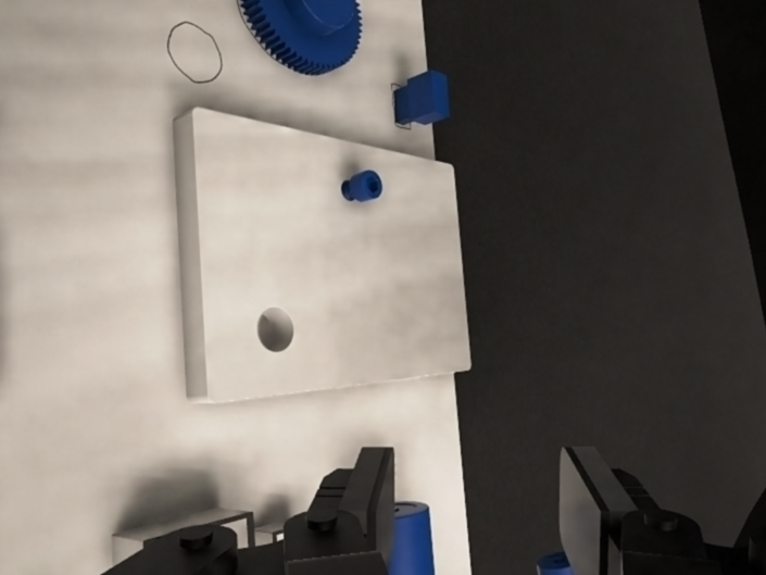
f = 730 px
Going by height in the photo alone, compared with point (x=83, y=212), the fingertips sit lower.
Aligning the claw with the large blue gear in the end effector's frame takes 3 inches left and 5 inches up.
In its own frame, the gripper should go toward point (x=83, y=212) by 5 inches left and 2 inches up.
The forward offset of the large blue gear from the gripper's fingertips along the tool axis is 7 inches.
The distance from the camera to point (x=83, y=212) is 9 inches.
